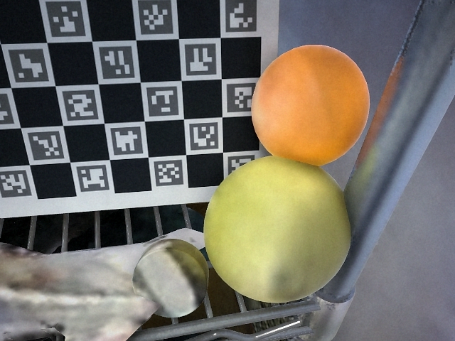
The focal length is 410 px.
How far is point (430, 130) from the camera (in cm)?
16.5
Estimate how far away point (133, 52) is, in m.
0.198
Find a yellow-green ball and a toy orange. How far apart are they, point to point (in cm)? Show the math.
Yellow-green ball: at (301, 248), depth ≈ 18.6 cm
Toy orange: at (321, 102), depth ≈ 18.4 cm
Offset across the image ≈ 6.6 cm
Depth offset = 18.6 − 18.4 = 0.2 cm
Straight-line distance = √(offset across the image² + depth offset²) = √(6.6² + 0.2²) = 6.6 cm
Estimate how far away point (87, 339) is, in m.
0.196
